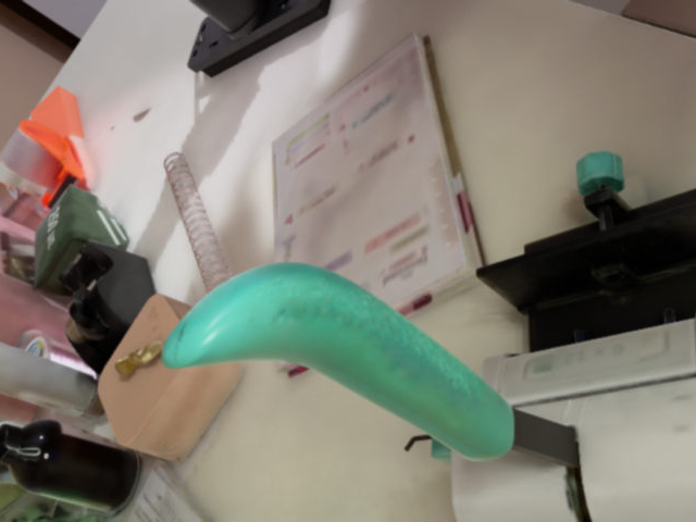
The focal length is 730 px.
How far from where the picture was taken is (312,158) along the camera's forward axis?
562 millimetres

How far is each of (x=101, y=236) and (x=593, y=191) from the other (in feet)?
1.775

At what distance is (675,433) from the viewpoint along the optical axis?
235 mm

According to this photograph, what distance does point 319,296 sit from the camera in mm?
165

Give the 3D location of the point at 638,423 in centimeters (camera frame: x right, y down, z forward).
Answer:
(9.6, 5.4, 24.4)

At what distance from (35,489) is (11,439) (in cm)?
4.1

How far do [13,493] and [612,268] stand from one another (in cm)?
51.2

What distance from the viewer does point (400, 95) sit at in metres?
0.517

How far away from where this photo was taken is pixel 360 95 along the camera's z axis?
1.813 feet

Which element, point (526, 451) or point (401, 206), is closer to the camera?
point (526, 451)

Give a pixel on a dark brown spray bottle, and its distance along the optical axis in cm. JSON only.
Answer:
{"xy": [66, 471], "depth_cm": 53.3}

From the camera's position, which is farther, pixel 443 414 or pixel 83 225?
pixel 83 225

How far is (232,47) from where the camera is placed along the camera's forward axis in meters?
0.731

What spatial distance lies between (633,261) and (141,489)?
39.4 cm

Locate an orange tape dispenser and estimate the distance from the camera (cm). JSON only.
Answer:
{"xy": [60, 164], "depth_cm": 94.1}

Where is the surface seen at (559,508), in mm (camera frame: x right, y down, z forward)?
(72, 84, 252)

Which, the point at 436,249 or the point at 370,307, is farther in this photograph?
the point at 436,249

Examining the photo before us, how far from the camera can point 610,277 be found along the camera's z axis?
32.7 cm

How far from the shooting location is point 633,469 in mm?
239
